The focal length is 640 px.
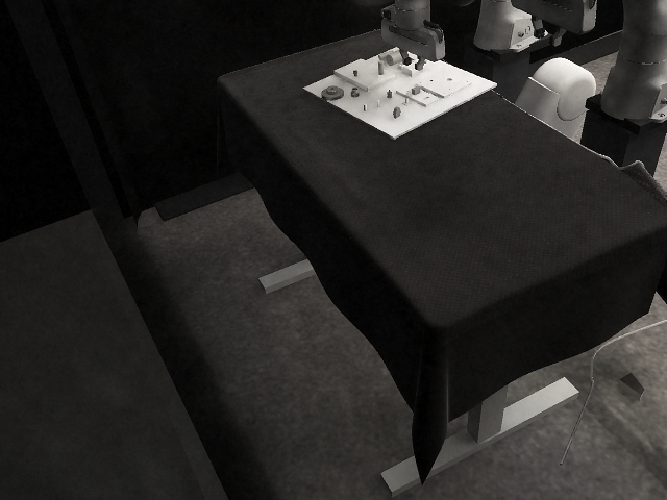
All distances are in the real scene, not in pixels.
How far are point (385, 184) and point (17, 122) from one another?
1.724m

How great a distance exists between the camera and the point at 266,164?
5.684 feet

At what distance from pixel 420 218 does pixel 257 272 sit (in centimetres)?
119.5

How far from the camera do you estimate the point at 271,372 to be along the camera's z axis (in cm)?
208.6

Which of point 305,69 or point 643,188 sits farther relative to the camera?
point 305,69

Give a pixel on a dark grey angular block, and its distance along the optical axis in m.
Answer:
(631, 388), 1.896 m

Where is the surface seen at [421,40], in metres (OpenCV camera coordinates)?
(0.221, -0.527, 1.617)

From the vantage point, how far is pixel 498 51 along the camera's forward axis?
1878 millimetres

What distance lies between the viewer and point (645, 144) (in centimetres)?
160.1

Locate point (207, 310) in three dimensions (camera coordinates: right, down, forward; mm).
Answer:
(-452, 219, 2319)

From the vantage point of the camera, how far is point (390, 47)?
2016 mm

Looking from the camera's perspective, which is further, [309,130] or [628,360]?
[628,360]

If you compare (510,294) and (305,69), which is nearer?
(510,294)

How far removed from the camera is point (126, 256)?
2.586m

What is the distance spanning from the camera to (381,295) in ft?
4.258

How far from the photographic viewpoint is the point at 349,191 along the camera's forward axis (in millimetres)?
1456

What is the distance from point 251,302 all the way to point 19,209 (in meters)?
1.135

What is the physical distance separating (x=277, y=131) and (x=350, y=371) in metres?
0.821
